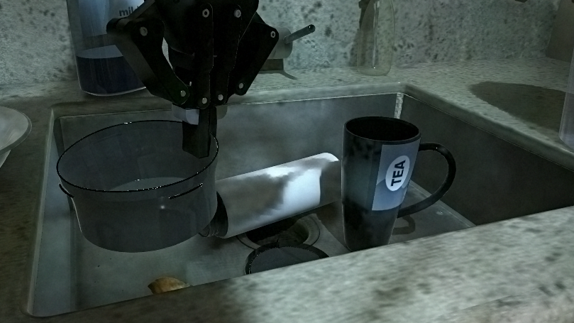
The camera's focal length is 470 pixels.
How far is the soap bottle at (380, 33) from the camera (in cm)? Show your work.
True span ≈ 5.8 cm
Endpoints: (359, 32), (395, 35)
Span in pixels = √((395 − 359)² + (35 − 32)²) = 36 px
Depth = focal length × true span / span in pixels = 470 × 5.8 / 36 = 75.7 cm
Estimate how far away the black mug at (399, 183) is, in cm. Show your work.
True span ≈ 12.7 cm
Endpoints: (341, 183), (451, 183)
Span in pixels = 451 − 341 = 110 px
Depth = focal length × true span / span in pixels = 470 × 12.7 / 110 = 54.3 cm
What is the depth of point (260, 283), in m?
0.29
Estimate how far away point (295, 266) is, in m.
0.30
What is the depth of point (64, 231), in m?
0.53
